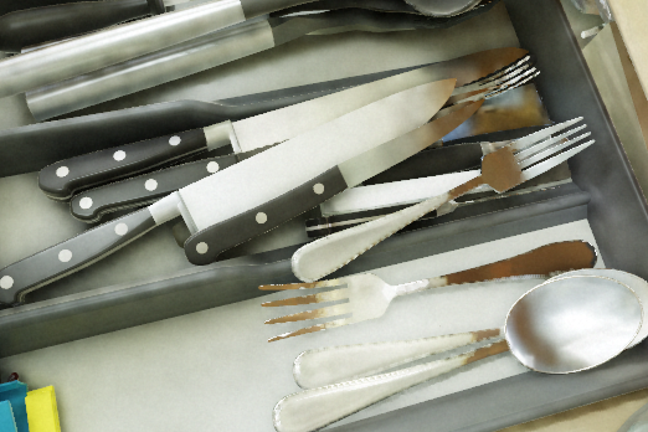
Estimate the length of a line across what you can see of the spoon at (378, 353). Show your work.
True size ≈ 13.0 cm
Endpoints: (293, 372), (503, 327)
Size in the image = √((503 - 293)² + (372 - 327)²) = 215 px
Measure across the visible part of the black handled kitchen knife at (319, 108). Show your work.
True size ≈ 33.2 cm
Endpoints: (39, 189), (526, 49)
Size in the image = √((526 - 39)² + (189 - 49)²) = 507 px
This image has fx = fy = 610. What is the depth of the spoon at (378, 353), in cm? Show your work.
Depth = focal length · true size / size in the image = 610 · 13.0 / 215 = 36.9 cm
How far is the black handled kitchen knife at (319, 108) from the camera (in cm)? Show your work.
Depth = focal length · true size / size in the image = 610 · 33.2 / 507 = 39.9 cm
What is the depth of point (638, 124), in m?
0.41
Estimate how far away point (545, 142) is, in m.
0.40
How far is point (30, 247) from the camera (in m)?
0.36
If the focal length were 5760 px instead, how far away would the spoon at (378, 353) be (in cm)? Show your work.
Depth = focal length · true size / size in the image = 5760 · 13.0 / 215 = 348.3 cm
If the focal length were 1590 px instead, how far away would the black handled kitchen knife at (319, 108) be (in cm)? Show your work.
Depth = focal length · true size / size in the image = 1590 · 33.2 / 507 = 104.1 cm
